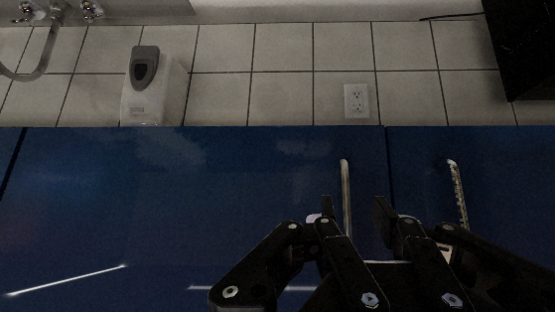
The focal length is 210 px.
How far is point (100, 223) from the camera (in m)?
0.229
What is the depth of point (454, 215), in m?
0.223
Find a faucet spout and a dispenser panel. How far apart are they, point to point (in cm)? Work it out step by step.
Faucet spout: at (54, 31), depth ≈ 66.3 cm
Dispenser panel: at (138, 67), depth ≈ 58.6 cm
Difference in the image plane ≈ 35.3 cm
Depth difference = 66.3 - 58.6 = 7.7 cm
Distance = √(difference in the image plane² + depth difference²) = √(35.3² + 7.7²) = 36.1 cm
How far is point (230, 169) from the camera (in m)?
0.239
